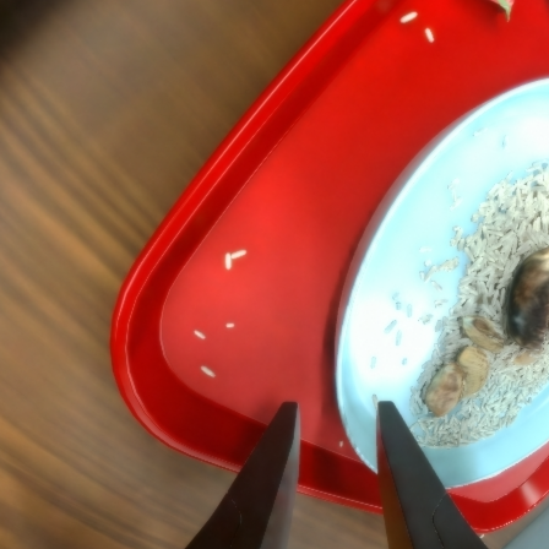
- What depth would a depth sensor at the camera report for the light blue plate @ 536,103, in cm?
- It's roughly 15.2 cm from the lens.
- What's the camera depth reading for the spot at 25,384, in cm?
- Looks like 14.4 cm.
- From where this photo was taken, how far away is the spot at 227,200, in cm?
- The camera is 13.6 cm from the spot at 227,200.
